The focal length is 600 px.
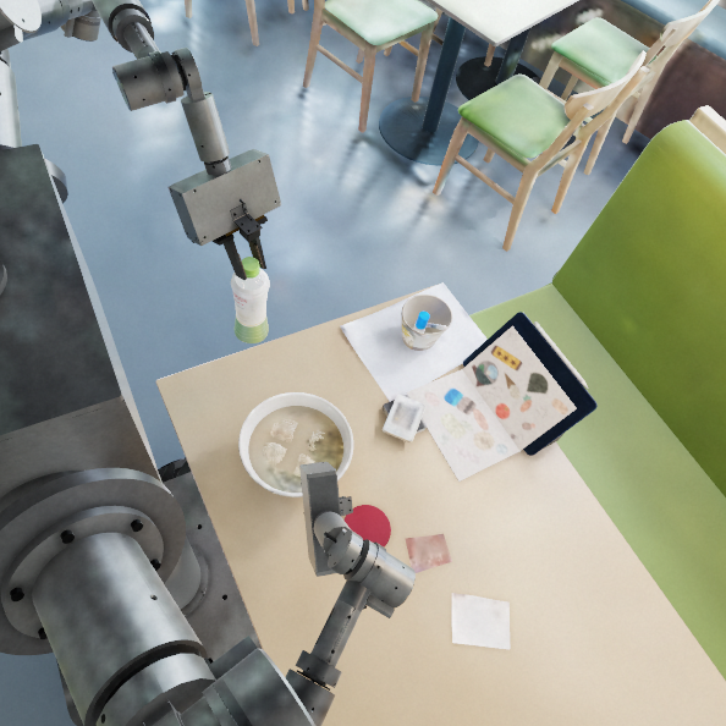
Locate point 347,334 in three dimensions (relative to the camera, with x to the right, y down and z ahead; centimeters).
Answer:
(-3.4, -6.5, 135.0)

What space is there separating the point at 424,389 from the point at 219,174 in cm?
65.0

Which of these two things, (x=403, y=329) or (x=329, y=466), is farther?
(x=403, y=329)

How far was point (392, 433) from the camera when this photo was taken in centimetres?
121.4

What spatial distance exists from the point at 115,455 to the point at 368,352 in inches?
33.70

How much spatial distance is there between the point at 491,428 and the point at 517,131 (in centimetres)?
147.0

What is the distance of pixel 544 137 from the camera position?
229.4cm

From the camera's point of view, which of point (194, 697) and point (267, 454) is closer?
point (194, 697)

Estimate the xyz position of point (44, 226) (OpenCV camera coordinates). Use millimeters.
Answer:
(-276, -118, 521)

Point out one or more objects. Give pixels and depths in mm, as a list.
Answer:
- chair (524, 116): 2336 mm
- open booklet (488, 421): 1283 mm
- white bowl (258, 421): 1133 mm
- whitish-grey rounded rectangular slab (405, 416): 1238 mm

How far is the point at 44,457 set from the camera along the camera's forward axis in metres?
0.471

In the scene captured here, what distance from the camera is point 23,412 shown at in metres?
0.432

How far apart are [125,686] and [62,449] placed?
194 millimetres

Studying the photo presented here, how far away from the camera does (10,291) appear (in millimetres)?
483

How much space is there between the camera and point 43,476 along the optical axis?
0.493 metres

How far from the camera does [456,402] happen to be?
1298mm

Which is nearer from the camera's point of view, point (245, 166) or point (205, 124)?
point (205, 124)

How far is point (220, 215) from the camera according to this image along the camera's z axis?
0.879 metres
